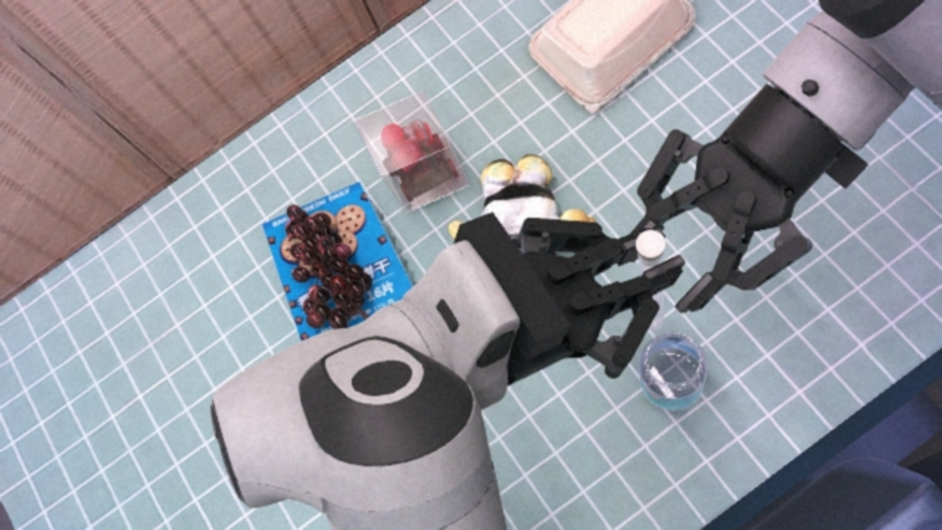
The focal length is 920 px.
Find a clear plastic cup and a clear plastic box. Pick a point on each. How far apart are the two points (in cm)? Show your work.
Clear plastic cup: at (671, 358), depth ≈ 96.4 cm
Clear plastic box: at (405, 134), depth ≈ 99.7 cm
Gap in the image plane ≈ 36.8 cm
Depth gap = 99.7 - 96.4 = 3.3 cm
Total distance = sqrt(gap in the image plane^2 + depth gap^2) = sqrt(36.8^2 + 3.3^2) = 36.9 cm
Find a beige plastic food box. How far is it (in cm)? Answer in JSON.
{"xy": [598, 43], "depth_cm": 104.6}
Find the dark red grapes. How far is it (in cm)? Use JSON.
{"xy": [315, 255], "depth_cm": 99.4}
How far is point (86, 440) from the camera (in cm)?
106.5
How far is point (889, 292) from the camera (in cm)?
94.8
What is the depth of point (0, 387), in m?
1.109
